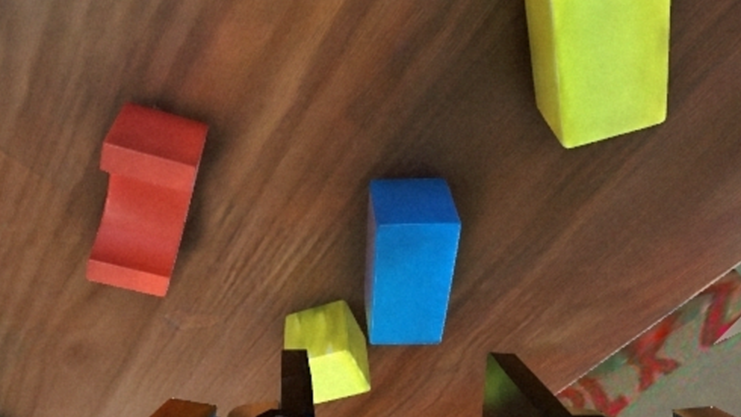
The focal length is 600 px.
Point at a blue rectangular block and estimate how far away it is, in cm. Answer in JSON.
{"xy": [422, 269], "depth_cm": 21.3}
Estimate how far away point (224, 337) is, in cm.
28.1
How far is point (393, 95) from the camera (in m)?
0.20
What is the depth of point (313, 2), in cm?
18.5
